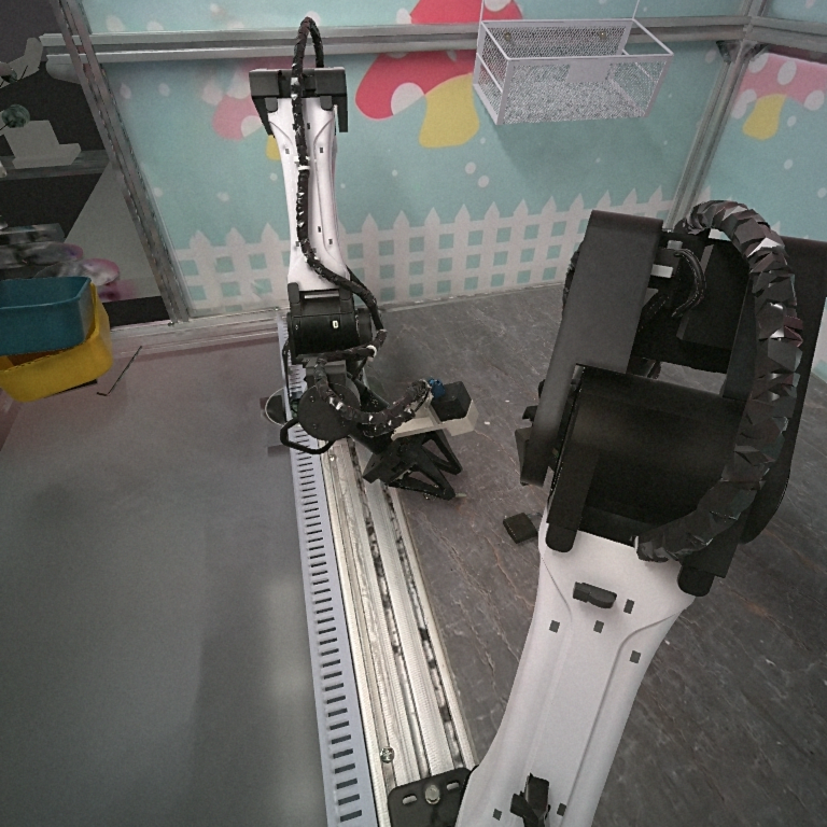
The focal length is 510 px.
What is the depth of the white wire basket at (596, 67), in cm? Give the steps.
True span ≈ 27.9 cm
Edges: (475, 62), (670, 62)
Span in pixels = 670 − 475 = 195 px
Depth = focal length × true span ÷ span in pixels = 510 × 27.9 ÷ 195 = 73.0 cm
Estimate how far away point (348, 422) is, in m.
0.473
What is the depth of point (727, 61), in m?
0.886
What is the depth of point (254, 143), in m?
0.800
